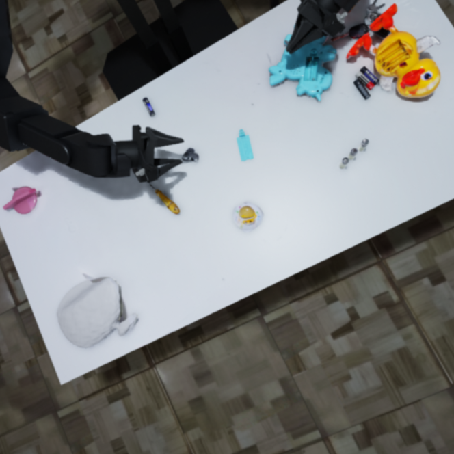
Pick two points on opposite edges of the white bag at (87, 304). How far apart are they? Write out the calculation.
Real size ≈ 15.5 cm
Opposite edges: (75, 285), (107, 335)
Apparent size = √((107 - 75)² + (335 - 285)²) = 59 px
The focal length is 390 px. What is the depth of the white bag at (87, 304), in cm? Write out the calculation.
Distance from the camera = focal length · real size / apparent size = 390 · 15.5 / 59 = 102.5 cm
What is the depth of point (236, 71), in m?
0.95
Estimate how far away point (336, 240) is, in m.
0.87
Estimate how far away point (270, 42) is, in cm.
93.7
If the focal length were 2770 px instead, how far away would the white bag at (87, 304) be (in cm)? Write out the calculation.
Distance from the camera = focal length · real size / apparent size = 2770 · 15.5 / 59 = 727.7 cm
